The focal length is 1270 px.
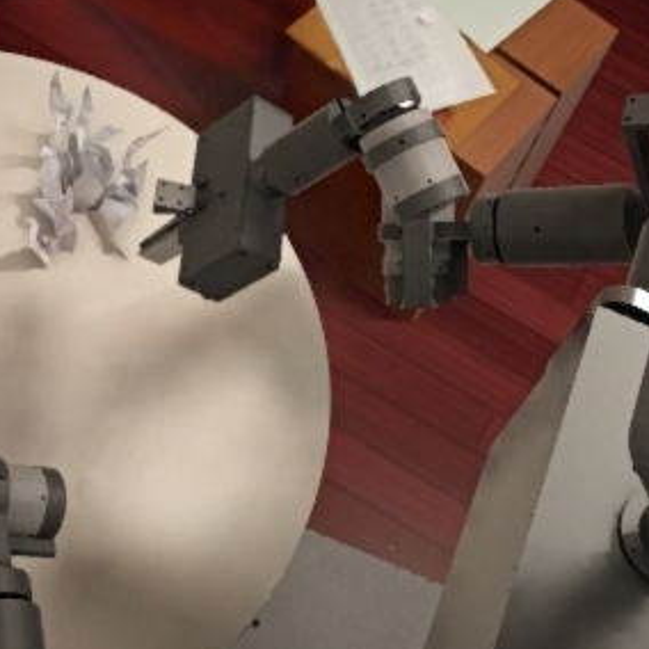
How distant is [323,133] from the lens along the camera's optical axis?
97.9 centimetres

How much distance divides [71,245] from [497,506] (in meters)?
0.603

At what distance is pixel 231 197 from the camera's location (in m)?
1.048

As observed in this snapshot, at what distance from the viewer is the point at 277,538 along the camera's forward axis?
1226 millimetres

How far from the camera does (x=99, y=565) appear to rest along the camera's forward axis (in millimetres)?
1183

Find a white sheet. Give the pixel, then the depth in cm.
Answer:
(485, 1), 202.3 cm

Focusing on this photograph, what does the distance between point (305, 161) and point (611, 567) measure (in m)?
0.410

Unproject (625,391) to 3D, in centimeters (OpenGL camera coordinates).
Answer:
(19.7, -4.4, -82.4)

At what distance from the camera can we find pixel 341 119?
97.1cm

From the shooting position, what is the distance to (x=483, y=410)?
7.246ft

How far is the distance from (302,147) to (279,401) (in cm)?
37.0

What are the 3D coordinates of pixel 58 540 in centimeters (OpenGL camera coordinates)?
(-24.5, -19.9, -118.7)

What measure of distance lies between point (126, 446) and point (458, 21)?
1039 millimetres

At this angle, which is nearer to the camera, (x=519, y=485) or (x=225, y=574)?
(x=519, y=485)

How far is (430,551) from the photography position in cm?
206.7

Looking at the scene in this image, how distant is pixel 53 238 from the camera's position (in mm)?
1293
